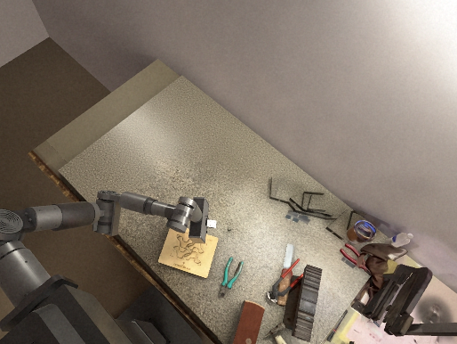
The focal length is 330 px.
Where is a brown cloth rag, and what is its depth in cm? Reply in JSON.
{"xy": [378, 268], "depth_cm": 128.2}
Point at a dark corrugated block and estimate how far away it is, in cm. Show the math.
Location: (306, 291)
Edge pixels: (295, 337), (308, 264)
Apparent span = √((308 - 295)² + (337 - 264)²) = 74 px
True span ≈ 25.6 cm
Distance from the camera = focal length · true span / apparent span = 330 · 25.6 / 74 = 114.2 cm
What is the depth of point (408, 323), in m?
1.027
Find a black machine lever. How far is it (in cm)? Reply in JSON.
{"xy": [444, 329], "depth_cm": 87.6}
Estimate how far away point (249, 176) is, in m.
1.495
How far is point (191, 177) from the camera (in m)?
1.497
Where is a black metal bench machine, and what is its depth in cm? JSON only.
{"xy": [380, 311], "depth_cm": 119.5}
